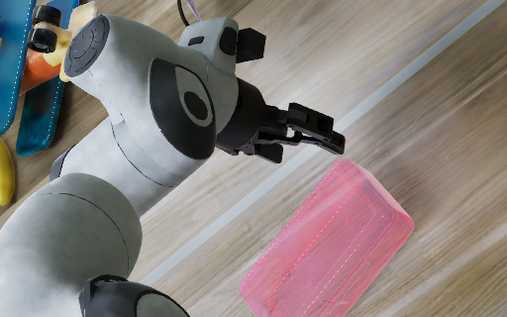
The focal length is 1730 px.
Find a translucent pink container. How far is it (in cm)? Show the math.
Pixel: (306, 251)
Endpoints: (286, 222), (367, 287)
Apparent size = sqrt((367 - 286)**2 + (287 - 222)**2) = 104 px
Real size ~ 12.3 cm
Distance from the camera = focal length * real size / apparent size = 1730 * 12.3 / 104 = 204.6 cm
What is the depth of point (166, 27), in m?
2.400
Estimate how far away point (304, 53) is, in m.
2.140
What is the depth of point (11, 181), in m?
2.505
